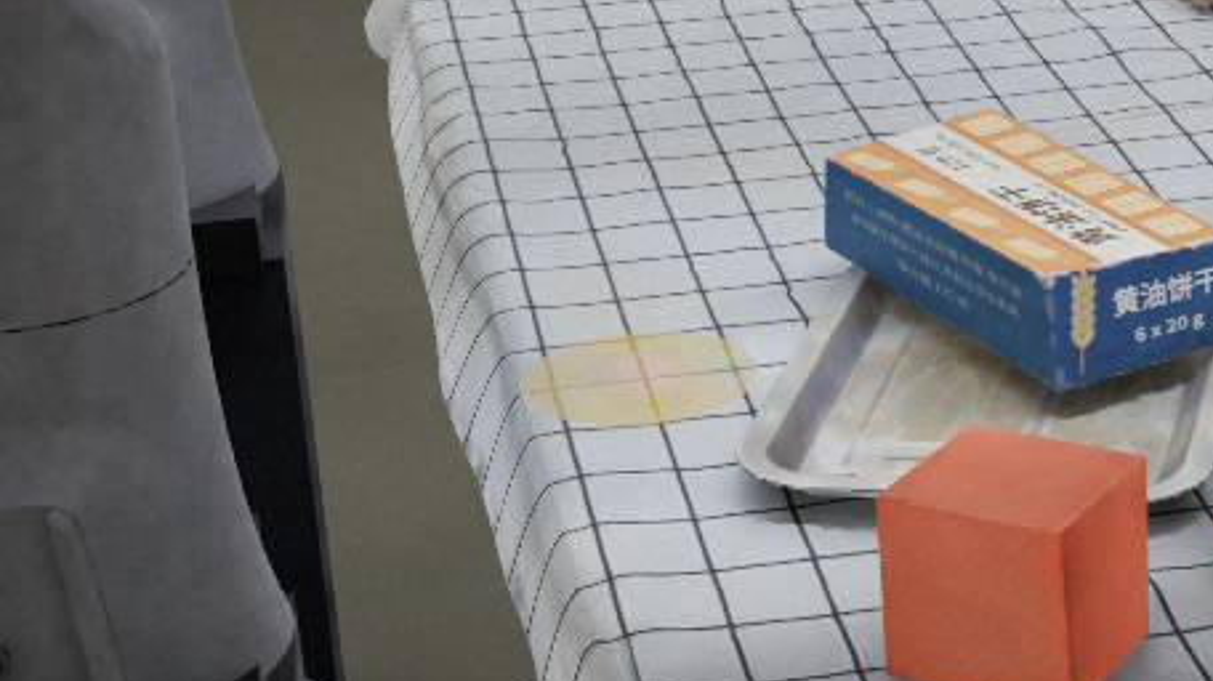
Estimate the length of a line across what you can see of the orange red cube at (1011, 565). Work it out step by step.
True size ≈ 9.9 cm
Edge pixels: (878, 541), (1148, 591)
Size in the image = √((1148 - 878)² + (591 - 541)²) = 275 px
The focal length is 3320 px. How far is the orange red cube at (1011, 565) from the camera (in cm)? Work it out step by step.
Depth = focal length × true size / size in the image = 3320 × 9.9 / 275 = 119.5 cm
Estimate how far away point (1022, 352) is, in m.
1.339
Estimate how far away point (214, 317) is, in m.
1.549
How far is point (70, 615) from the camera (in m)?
1.053
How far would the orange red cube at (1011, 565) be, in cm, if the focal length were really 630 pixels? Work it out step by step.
Depth = focal length × true size / size in the image = 630 × 9.9 / 275 = 22.7 cm
